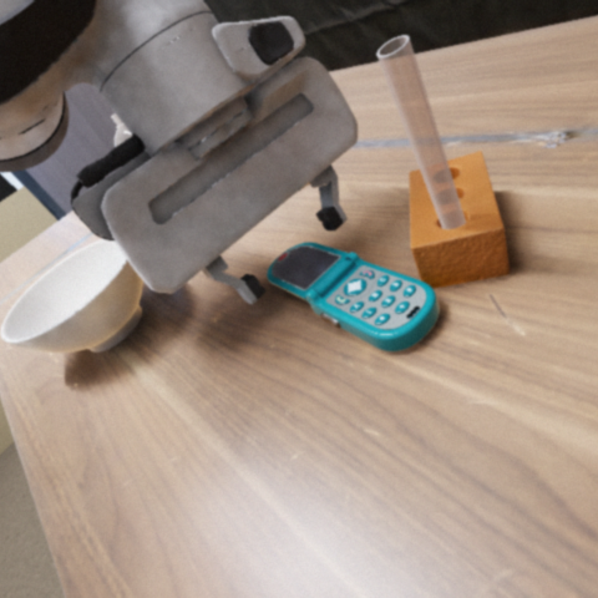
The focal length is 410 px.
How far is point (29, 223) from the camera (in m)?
1.74
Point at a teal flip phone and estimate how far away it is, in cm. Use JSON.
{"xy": [327, 285], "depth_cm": 29.6}
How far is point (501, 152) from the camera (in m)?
0.36
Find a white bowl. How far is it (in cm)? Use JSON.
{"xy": [95, 284], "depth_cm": 44.7}
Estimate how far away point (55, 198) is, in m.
1.84
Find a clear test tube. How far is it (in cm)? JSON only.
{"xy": [404, 90], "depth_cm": 19.2}
